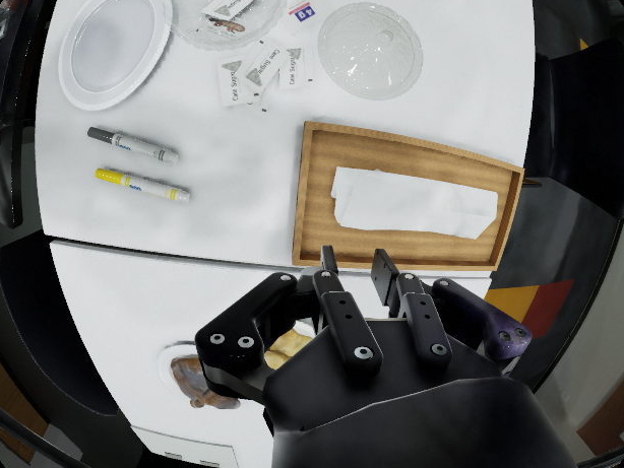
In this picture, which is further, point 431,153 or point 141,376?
point 141,376

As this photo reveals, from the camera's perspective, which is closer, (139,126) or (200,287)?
(139,126)

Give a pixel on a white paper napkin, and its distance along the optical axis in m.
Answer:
[374, 199], 0.290 m

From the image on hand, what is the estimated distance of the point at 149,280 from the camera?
32.5 cm

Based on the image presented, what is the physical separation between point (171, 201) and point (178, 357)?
0.264m

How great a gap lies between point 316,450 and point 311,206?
0.271 metres

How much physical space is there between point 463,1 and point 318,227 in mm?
375

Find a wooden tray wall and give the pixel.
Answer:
(424, 143)

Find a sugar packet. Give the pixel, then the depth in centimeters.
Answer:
(264, 59), 23.7 centimeters

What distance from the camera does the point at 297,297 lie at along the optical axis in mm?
118

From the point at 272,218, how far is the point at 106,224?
23.8 cm

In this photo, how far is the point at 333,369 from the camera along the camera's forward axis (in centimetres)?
7.3

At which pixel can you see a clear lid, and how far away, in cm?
(375,55), 21.8 cm

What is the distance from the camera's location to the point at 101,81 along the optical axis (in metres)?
0.220

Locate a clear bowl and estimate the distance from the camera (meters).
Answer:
(185,6), 0.187 meters

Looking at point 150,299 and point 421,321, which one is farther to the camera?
point 150,299

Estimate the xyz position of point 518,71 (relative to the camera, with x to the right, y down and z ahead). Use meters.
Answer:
(0.305, -0.238, 0.254)

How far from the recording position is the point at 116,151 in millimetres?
258

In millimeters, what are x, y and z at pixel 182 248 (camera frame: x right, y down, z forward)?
(-165, 18, 312)

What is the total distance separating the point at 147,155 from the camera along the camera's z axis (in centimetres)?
25.5

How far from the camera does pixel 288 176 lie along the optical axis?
29.2 cm

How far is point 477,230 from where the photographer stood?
31.6cm
